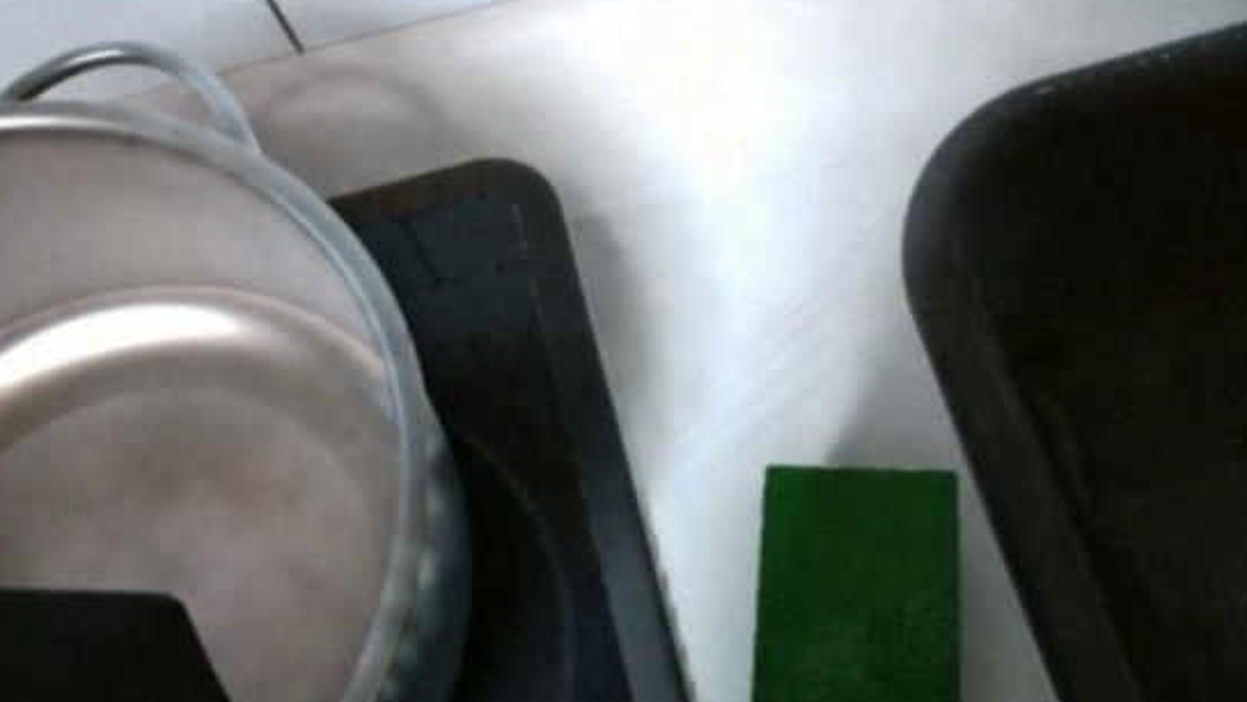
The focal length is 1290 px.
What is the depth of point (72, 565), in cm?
20.2
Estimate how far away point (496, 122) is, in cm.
24.1
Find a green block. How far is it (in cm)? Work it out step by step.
Pixel: (879, 540)
Opposite edges: (756, 623), (960, 629)
Span in the image = sqrt((960 - 756)^2 + (629 - 623)^2) = 204 px
Real span: about 2.6 cm
Distance from the camera = focal length * real span / span in the image = 1290 * 2.6 / 204 = 16.4 cm
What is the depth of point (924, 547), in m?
0.17
